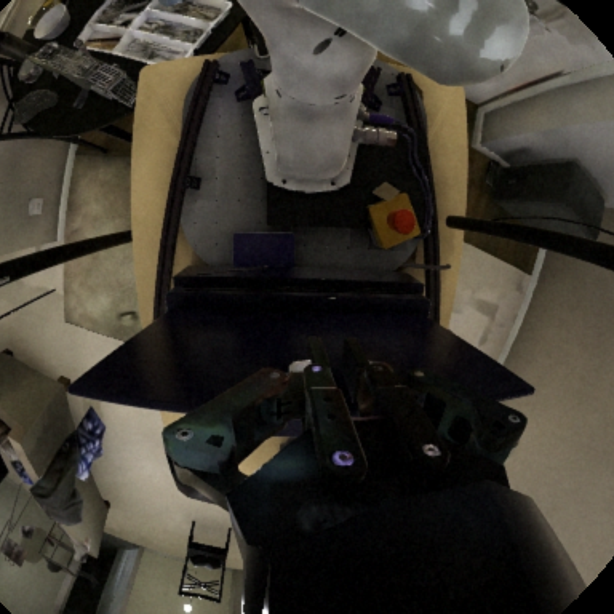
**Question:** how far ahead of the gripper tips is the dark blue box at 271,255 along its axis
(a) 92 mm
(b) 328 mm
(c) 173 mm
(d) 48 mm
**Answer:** (b)

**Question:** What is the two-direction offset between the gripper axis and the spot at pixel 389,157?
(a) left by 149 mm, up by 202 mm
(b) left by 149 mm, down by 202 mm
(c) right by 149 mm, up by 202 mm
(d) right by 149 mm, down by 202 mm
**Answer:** (c)

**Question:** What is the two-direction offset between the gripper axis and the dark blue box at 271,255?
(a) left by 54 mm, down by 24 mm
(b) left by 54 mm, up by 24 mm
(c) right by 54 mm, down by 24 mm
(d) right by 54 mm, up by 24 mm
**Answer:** (b)

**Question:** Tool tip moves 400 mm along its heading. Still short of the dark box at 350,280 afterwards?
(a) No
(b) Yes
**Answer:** (a)

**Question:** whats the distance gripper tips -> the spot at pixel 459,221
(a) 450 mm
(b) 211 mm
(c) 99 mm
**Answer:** (a)

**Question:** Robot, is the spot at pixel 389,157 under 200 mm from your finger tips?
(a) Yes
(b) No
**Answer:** (b)

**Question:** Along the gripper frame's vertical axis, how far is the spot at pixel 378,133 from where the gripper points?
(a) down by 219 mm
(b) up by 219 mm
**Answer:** (b)

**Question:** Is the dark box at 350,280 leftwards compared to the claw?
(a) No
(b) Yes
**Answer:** (a)

